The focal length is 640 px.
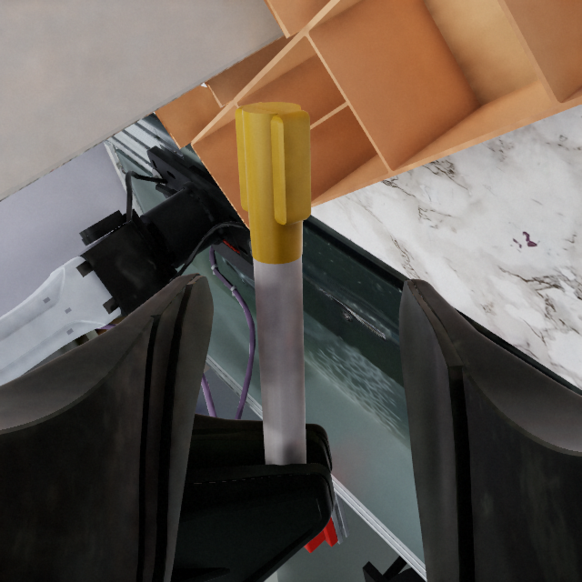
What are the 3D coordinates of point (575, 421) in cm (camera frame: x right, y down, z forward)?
(3.2, 1.5, 7.2)

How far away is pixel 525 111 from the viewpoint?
0.603ft

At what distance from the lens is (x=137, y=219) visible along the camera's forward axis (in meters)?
0.601

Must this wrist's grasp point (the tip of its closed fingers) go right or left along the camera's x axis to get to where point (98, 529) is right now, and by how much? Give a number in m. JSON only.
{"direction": "left", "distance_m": 0.030}

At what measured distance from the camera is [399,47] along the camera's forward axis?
23.9cm

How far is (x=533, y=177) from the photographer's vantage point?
0.309 m

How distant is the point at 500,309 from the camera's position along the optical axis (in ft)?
1.285

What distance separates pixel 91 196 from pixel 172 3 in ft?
2.235

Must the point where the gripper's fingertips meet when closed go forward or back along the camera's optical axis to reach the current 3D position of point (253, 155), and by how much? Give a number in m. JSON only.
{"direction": "back", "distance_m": 0.030}

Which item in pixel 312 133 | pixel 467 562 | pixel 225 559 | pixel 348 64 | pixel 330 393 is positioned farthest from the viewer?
pixel 330 393

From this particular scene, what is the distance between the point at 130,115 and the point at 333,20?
9.0cm

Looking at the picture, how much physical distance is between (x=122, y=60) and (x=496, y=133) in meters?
0.153

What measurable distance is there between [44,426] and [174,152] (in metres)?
0.644

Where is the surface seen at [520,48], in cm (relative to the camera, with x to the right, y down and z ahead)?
(8.0, -8.5, 22.3)

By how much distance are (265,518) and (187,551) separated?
2.2 centimetres

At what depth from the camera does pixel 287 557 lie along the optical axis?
0.477 feet

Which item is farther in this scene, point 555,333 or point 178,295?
point 555,333

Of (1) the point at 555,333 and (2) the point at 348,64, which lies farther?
(1) the point at 555,333

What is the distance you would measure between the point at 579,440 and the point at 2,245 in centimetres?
89.3

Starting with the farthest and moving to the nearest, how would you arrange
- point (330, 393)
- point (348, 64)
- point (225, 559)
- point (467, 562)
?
point (330, 393)
point (348, 64)
point (225, 559)
point (467, 562)

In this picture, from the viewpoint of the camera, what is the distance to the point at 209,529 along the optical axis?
0.475 ft

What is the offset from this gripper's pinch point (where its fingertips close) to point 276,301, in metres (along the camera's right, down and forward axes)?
(-0.006, 0.008, -0.018)

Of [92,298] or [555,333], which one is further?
[92,298]

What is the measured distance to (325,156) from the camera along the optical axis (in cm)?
31.4

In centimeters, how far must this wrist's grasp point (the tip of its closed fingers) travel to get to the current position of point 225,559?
7.1

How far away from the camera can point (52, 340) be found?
1.723 ft

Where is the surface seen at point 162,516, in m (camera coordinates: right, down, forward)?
(-0.024, 0.042, 0.119)
